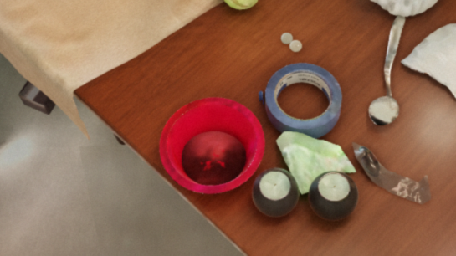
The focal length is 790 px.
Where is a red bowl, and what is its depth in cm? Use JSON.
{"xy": [214, 137], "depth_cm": 113.6}
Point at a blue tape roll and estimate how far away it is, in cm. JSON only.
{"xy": [280, 83], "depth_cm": 115.7}
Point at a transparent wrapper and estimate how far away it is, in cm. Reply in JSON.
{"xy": [402, 185], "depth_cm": 109.3}
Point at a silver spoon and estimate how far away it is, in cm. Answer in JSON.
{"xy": [386, 111], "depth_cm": 113.9}
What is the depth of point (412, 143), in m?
1.129
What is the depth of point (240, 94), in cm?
118.0
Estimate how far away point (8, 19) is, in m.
1.254
